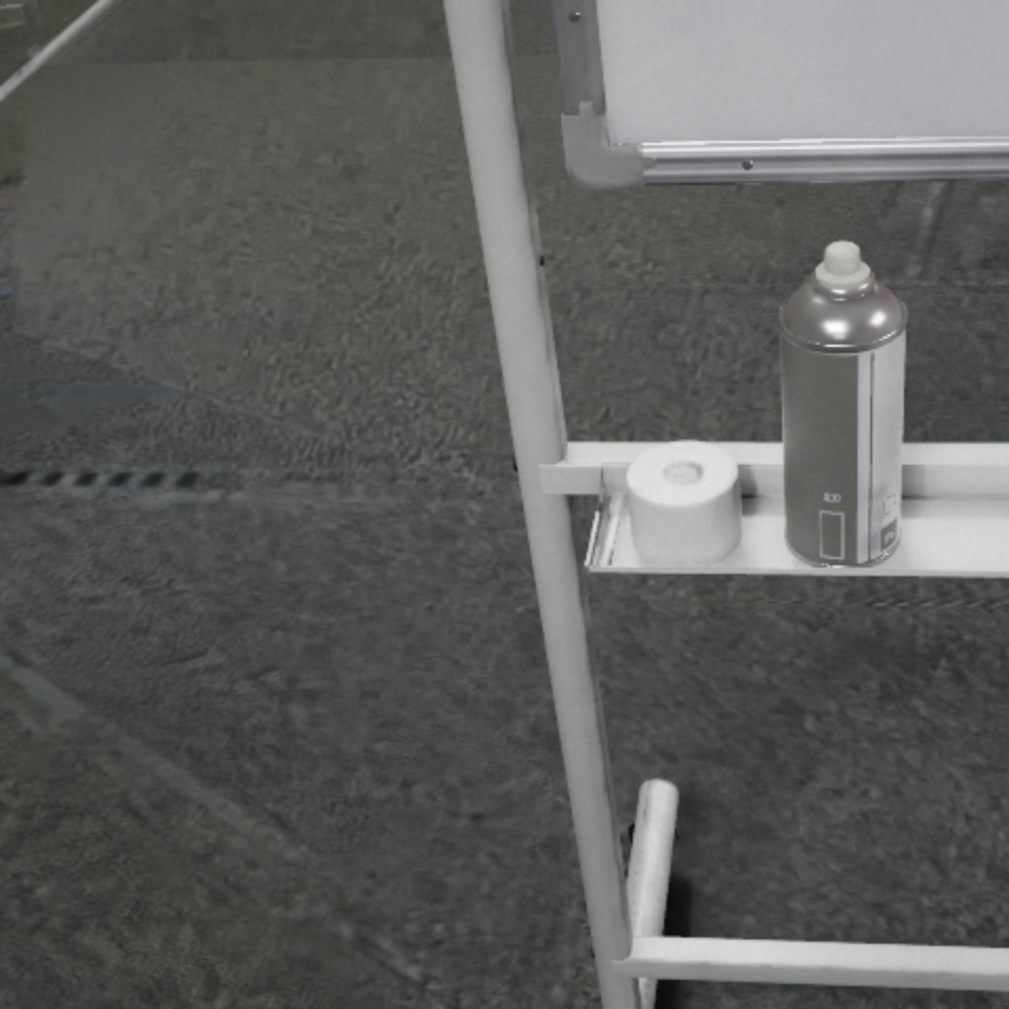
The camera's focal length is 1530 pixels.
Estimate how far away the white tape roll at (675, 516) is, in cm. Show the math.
Actual size: about 7.3 cm
Edge pixels: (684, 441), (684, 565)
Apparent size = 565 - 441 = 124 px
Distance from the camera = focal length * actual size / apparent size = 1530 * 7.3 / 124 = 90.1 cm
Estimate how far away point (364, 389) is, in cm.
226.6
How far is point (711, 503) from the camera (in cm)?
83.0
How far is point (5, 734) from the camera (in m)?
1.721
